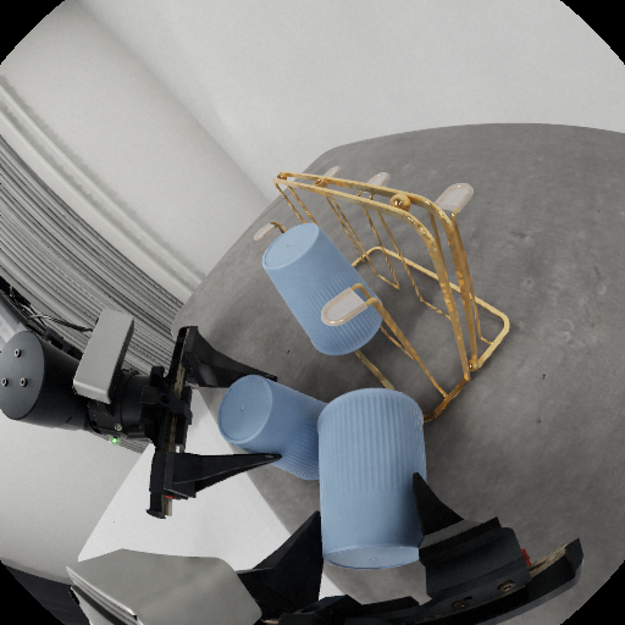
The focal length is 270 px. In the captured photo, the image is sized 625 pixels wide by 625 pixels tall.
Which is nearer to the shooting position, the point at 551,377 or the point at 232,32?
the point at 551,377

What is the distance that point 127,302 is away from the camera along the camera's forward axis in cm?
114.4

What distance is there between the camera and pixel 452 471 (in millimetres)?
175

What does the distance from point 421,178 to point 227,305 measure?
1.478ft

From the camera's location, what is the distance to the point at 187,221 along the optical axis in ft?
4.071

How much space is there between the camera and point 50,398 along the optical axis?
111 mm

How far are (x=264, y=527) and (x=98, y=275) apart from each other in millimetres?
1317

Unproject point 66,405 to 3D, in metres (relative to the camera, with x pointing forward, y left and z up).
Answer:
(0.127, 0.169, -0.064)

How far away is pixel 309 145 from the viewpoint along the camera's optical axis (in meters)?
0.879

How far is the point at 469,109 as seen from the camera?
1.387 feet

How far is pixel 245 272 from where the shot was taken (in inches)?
23.19

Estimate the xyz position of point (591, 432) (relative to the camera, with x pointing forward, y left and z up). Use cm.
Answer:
(11.7, -21.4, -9.2)

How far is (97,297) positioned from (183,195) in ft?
2.169

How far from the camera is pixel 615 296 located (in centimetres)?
14.6

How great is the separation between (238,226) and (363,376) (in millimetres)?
1341

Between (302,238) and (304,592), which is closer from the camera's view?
(304,592)

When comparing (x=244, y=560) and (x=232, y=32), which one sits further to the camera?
(x=232, y=32)
